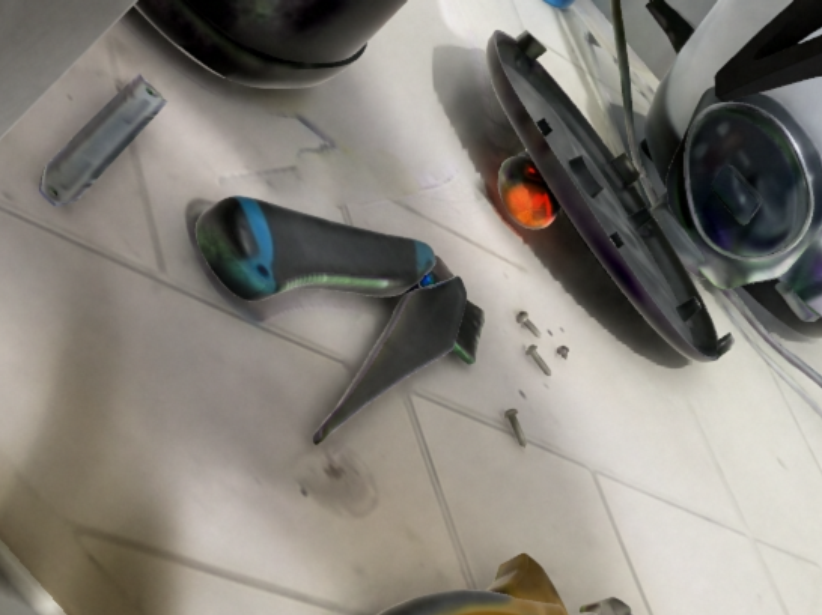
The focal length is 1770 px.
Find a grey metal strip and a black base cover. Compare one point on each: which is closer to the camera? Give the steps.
Grey metal strip: pixel (118, 133), depth: about 62.1 cm
Black base cover: pixel (611, 203), depth: about 94.0 cm
Compare the depths: 62.1 < 94.0
Closer to the camera: grey metal strip
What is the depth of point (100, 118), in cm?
61.4
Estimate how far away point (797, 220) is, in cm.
94.1
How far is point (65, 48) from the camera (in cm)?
28.7
